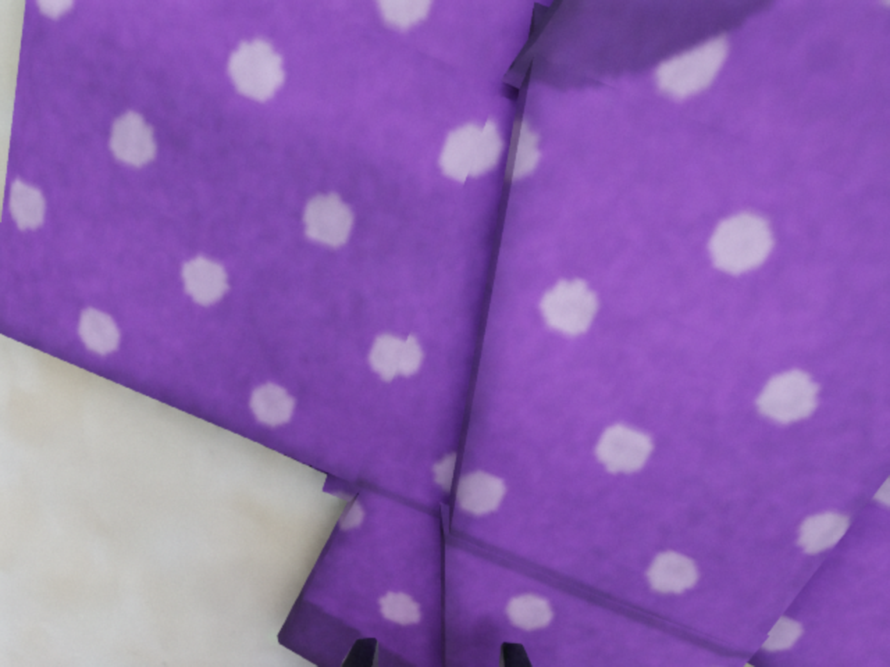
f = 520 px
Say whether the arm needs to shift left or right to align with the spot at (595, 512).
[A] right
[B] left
A
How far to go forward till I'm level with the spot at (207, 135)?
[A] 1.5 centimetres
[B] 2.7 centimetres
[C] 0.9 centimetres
B
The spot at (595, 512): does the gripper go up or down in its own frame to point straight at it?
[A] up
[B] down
A
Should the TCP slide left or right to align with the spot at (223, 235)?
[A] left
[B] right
A
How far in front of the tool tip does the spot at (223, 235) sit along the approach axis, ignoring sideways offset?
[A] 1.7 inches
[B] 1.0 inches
B
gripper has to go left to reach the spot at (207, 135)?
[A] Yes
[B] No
A
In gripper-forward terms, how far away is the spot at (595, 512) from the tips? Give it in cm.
1.0 centimetres
